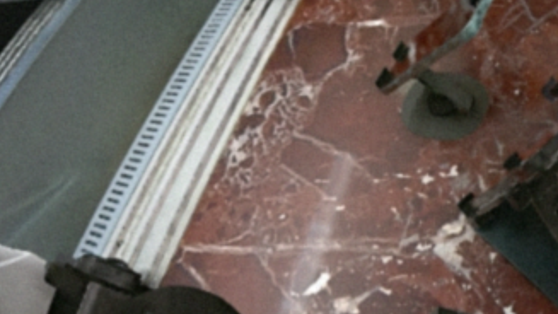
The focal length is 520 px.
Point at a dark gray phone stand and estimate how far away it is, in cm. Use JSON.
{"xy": [434, 115], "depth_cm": 49.6}
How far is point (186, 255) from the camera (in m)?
0.466
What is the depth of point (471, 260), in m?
0.398
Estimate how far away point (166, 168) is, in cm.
54.3
